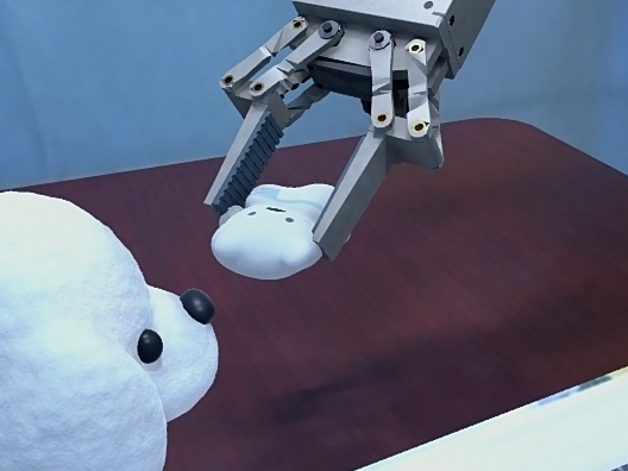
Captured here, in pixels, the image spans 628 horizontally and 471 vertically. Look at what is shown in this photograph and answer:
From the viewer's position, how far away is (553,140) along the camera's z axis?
85.7 cm

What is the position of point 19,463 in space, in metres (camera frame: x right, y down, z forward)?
(-0.081, 0.062, 0.227)

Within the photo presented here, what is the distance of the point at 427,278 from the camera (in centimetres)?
61.2

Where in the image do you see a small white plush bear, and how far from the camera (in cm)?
(281, 231), 36.7 cm

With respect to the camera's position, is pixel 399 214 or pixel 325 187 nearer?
pixel 325 187

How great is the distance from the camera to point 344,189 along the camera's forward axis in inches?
14.76

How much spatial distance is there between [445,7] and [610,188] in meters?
0.413

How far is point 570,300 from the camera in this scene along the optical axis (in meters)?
0.580

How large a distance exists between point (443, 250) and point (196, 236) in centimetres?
19.7

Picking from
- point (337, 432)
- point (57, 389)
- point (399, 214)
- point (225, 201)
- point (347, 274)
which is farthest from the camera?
point (399, 214)

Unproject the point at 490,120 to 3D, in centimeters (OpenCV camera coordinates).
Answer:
(18.8, -12.2, 91.9)

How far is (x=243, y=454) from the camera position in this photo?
44.6 centimetres

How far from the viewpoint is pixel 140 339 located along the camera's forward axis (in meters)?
0.268

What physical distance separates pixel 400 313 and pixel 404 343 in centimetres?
3.6

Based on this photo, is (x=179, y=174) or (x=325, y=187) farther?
(x=179, y=174)

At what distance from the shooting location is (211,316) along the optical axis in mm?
301

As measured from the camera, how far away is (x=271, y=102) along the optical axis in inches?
16.32

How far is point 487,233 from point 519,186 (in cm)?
10.3
